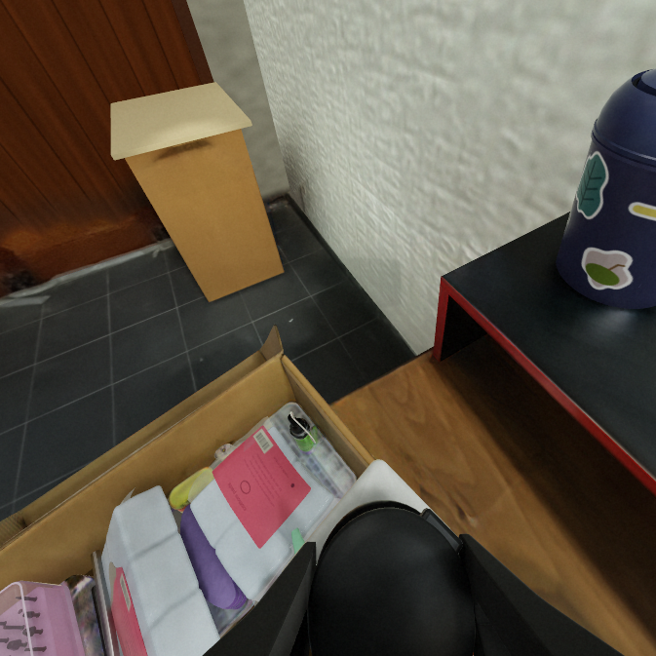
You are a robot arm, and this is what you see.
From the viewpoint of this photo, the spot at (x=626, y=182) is 21 centimeters away.
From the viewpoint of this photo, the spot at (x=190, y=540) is 36 centimeters away.
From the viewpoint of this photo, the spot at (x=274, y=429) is 39 centimeters away.
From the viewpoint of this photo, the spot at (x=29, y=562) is 35 centimeters away.
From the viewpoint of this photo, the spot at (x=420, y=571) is 10 centimeters away.
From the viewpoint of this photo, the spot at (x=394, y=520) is 10 centimeters away.
